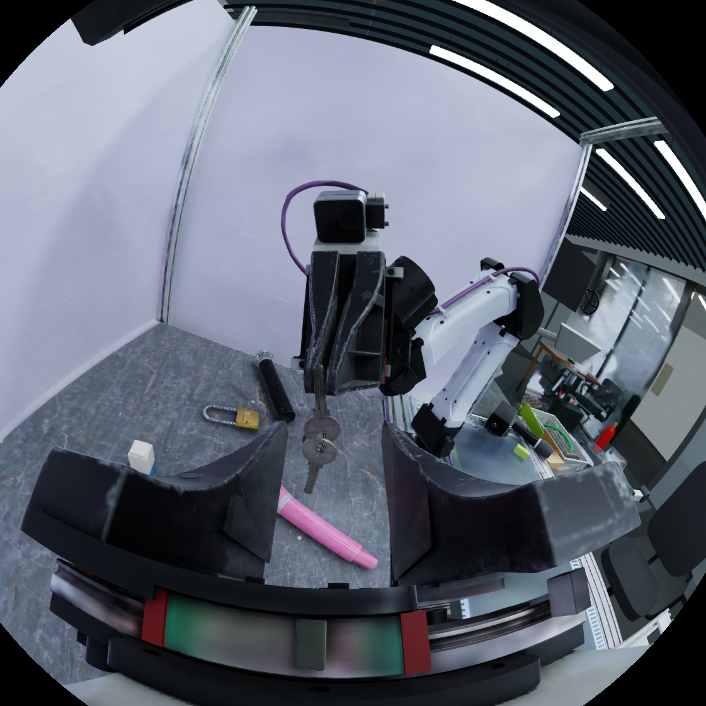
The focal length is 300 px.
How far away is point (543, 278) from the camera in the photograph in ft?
2.34

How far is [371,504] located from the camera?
0.49 m

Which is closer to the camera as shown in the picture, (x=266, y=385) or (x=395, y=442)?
(x=395, y=442)

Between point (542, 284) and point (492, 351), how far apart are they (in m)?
0.46

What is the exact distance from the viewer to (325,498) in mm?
469

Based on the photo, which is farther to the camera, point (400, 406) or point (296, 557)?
point (400, 406)

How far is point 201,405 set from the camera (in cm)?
54.8

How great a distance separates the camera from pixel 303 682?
0.02m

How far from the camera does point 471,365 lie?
1.539 feet

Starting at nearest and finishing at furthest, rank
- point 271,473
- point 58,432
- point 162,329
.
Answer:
1. point 271,473
2. point 58,432
3. point 162,329

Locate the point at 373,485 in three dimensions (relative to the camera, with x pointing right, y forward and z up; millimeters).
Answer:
(41, 532, -256)

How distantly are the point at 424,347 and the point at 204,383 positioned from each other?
499mm

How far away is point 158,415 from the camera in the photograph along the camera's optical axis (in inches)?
18.66

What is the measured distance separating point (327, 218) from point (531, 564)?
246 millimetres

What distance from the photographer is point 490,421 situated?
33.80 inches

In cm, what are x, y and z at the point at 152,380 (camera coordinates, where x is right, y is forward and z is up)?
(-43.8, 54.3, -6.1)

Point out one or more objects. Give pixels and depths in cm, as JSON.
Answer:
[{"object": "brass padlock", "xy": [245, 415], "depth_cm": 55.0}, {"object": "black microphone", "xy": [279, 399], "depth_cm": 60.3}, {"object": "small silver keys", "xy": [315, 461], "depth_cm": 15.6}, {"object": "pink microphone", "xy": [320, 528], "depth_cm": 38.0}]

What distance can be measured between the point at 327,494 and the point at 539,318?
0.47 m
